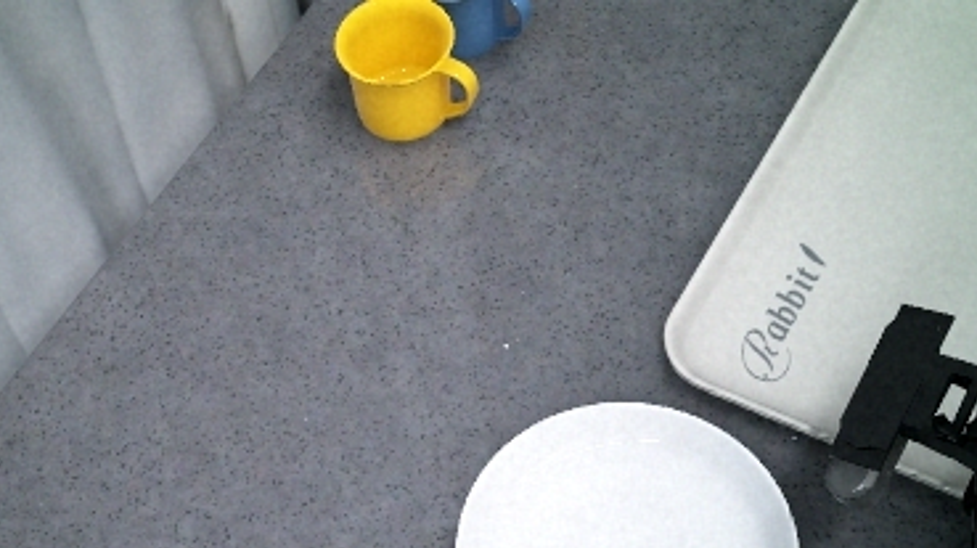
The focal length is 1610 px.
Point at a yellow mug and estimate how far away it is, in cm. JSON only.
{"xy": [417, 54], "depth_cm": 108.1}
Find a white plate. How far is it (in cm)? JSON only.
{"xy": [586, 504], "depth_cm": 91.2}
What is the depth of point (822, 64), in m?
1.03
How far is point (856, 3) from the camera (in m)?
1.05
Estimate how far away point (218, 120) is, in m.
1.15
